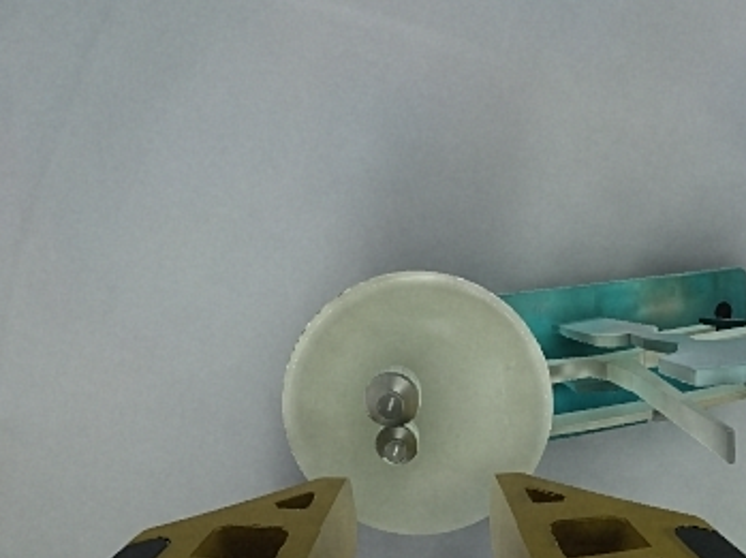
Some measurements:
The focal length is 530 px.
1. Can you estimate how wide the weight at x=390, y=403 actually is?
14 mm.
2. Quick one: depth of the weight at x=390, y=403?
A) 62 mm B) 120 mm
B
